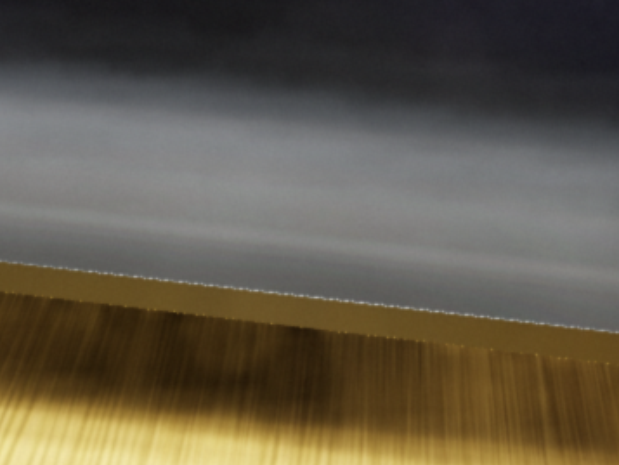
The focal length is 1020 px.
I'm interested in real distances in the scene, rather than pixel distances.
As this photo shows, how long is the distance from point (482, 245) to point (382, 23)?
0.16 meters

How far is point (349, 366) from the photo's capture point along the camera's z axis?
47.9 centimetres

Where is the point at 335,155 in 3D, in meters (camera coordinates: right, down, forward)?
(0.010, -0.030, 0.394)

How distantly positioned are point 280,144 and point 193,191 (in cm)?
4.4

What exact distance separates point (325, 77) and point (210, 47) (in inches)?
2.20

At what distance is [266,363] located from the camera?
0.48 metres

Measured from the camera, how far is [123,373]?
47.0 cm

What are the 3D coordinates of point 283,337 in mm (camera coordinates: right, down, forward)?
(-13, 50, 491)

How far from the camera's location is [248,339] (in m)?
0.49

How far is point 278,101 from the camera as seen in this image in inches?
16.60

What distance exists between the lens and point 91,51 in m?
0.45

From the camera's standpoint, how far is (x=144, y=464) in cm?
43.3

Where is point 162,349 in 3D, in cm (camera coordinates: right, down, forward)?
(-6.9, 5.5, 48.2)

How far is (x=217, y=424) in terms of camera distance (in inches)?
17.74

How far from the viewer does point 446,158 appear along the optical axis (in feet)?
1.30
